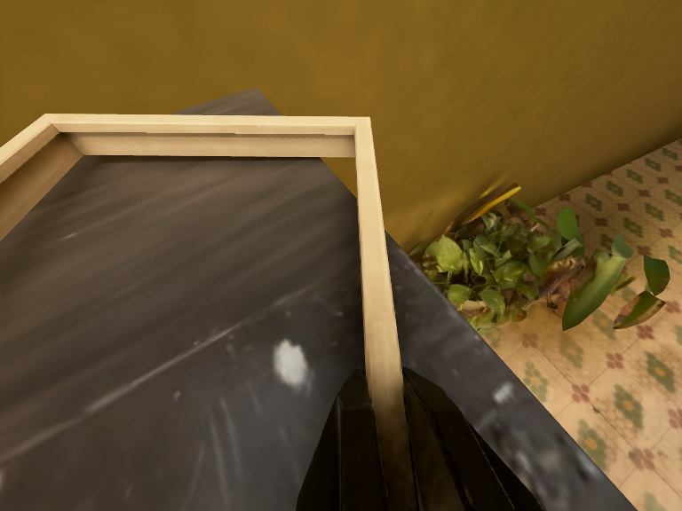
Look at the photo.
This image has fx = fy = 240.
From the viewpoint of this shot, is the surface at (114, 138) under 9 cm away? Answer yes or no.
No

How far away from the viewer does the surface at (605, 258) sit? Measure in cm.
53.1 cm

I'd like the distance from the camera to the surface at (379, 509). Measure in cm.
3.7 cm

